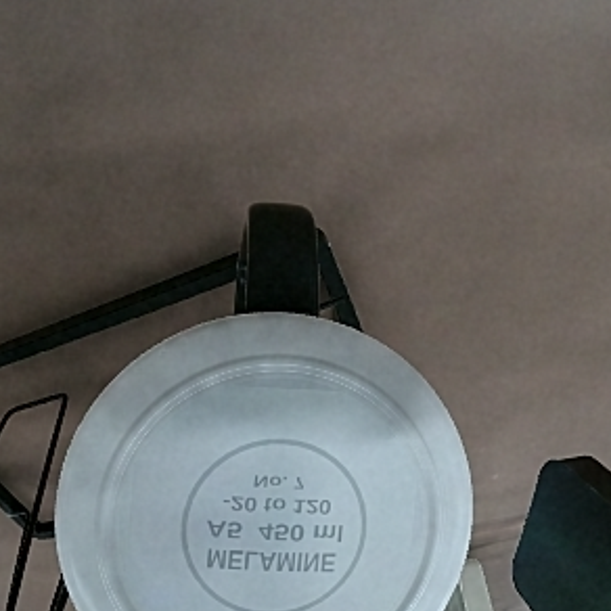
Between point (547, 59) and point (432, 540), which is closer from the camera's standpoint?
point (432, 540)

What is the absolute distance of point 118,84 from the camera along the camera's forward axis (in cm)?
18.1

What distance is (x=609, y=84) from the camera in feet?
0.656

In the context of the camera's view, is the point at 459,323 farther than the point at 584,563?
Yes

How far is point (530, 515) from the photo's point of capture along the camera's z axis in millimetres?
76

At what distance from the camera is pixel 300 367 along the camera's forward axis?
11.2 cm

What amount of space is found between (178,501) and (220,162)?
5.23 inches

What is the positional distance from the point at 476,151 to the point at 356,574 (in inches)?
6.34

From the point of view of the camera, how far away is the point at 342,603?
0.105m

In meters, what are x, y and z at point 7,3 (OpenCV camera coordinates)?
(-0.098, -0.104, 0.158)

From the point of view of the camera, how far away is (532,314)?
0.847ft

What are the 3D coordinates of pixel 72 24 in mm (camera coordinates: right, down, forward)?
(-76, -96, 166)

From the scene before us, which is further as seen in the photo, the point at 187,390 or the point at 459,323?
the point at 459,323

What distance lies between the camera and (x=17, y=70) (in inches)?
6.76

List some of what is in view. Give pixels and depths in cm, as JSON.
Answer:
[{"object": "white cup", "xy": [289, 505], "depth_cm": 10.7}]

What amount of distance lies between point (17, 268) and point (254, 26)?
0.137 m

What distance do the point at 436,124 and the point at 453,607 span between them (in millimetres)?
311

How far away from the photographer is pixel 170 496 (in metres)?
0.104
